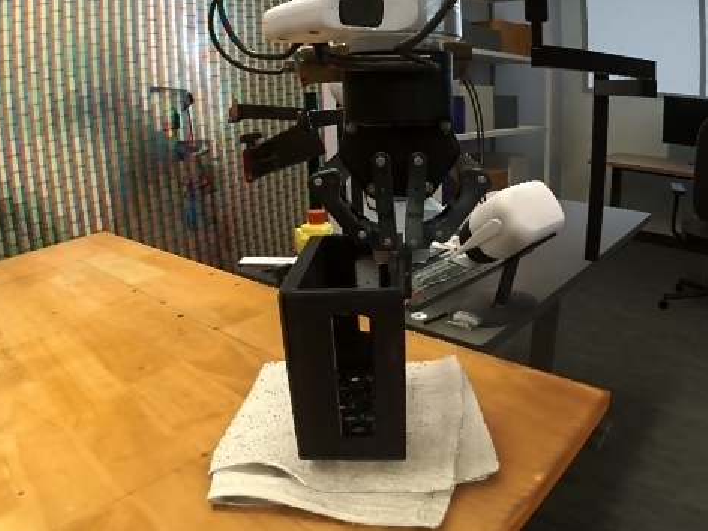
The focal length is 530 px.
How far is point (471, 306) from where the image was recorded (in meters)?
0.861

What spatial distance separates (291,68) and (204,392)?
0.318 metres

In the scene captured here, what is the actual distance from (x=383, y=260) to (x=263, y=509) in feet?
0.655

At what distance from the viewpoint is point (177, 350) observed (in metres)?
0.602

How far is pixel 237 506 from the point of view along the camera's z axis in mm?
354

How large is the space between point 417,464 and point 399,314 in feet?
0.421

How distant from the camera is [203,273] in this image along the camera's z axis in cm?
87.3

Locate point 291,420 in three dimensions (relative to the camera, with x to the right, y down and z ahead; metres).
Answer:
(-0.053, 0.131, 0.438)

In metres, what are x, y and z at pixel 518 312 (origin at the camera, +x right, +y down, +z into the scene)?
(0.264, 0.075, 0.831)

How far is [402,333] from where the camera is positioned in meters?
0.329

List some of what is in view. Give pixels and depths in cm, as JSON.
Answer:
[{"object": "headset", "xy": [516, 209], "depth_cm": 72.2}, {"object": "black open-top container", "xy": [323, 272], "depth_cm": 44.4}]

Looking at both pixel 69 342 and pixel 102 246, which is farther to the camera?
pixel 102 246

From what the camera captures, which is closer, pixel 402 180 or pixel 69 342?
pixel 402 180

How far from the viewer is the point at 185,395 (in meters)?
0.505

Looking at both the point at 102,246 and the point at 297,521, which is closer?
the point at 297,521

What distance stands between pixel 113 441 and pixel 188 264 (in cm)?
53.0

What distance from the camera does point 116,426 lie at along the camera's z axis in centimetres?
45.0

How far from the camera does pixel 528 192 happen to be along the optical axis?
0.755 metres
